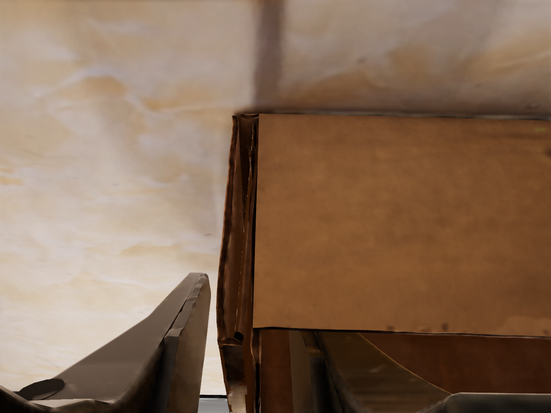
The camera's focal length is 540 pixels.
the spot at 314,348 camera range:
3.9 inches.
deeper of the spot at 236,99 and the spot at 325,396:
The spot at 236,99.
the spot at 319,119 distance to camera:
4.6 inches.
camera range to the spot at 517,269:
3.8 inches.
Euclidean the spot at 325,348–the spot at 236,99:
2.1 inches.
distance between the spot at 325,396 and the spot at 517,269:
1.6 inches.
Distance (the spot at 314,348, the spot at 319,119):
1.9 inches.
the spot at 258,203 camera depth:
4.1 inches.
